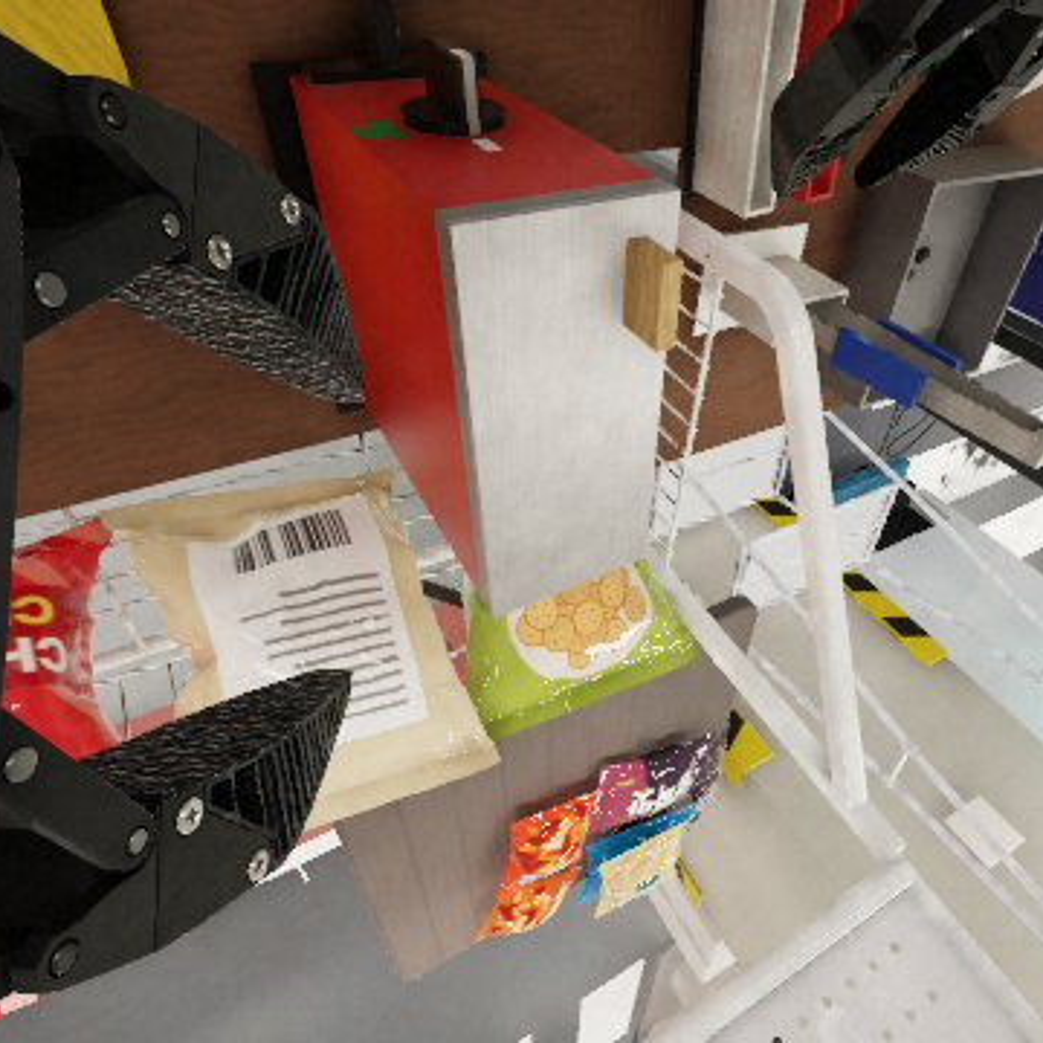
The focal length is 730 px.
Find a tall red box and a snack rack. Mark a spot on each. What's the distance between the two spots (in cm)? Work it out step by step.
Tall red box: pixel (534, 459), depth: about 26.3 cm
Snack rack: pixel (928, 948), depth: about 38.4 cm
Offset in the image plane: about 31.4 cm
Depth offset = 38.4 - 26.3 = 12.1 cm
Total distance = sqrt(offset in the image plane^2 + depth offset^2) = sqrt(31.4^2 + 12.1^2) = 33.7 cm
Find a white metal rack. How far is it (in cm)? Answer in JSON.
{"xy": [850, 522], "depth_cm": 181.3}
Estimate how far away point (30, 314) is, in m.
0.086
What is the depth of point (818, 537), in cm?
38.6
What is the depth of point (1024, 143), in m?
0.602
